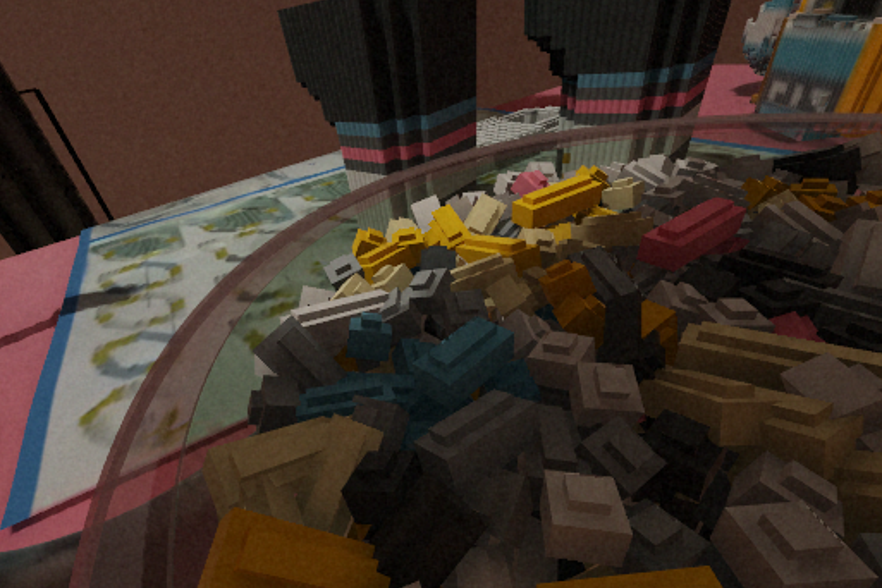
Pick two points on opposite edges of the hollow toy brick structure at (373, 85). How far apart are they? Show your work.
Physical size: about 6.9 cm
Edges: (314, 100), (475, 62)
Apparent size = sqrt((475 - 314)^2 + (100 - 62)^2) = 165 px
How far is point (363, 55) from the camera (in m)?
0.152
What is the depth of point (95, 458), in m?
0.131
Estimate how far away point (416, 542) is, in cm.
4.0
